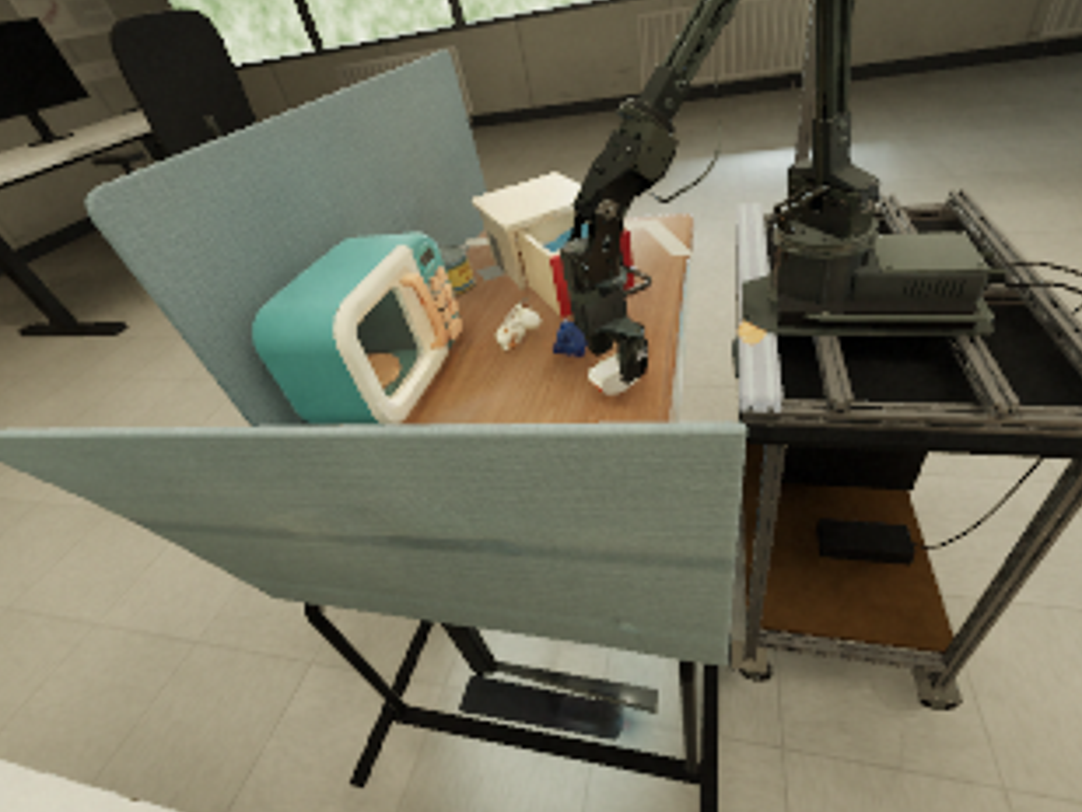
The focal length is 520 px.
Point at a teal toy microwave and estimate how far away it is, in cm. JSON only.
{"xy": [386, 348], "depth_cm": 54.7}
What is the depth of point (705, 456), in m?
0.309
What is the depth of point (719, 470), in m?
0.319
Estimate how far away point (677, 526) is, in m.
0.382
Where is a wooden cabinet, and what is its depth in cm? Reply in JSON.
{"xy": [512, 204], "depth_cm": 75.8}
